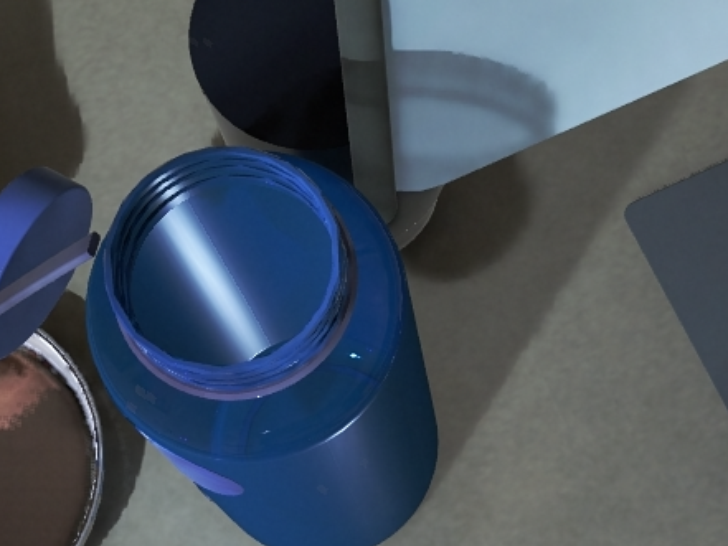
Which object, the blue water bottle seen at (x=220, y=310) or the spot at (x=509, y=5), has more distance to the camera? Format: JSON
Answer: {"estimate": "blue water bottle seen at (x=220, y=310)"}
Could you estimate how far the spot at (x=519, y=347) is from the camera (inches)? Format: JSON
Answer: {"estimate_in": 29.9}
Between the spot at (x=337, y=103) and the spot at (x=88, y=467), how much farther out is the latter (inches)? Format: JSON
Answer: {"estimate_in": 5.7}
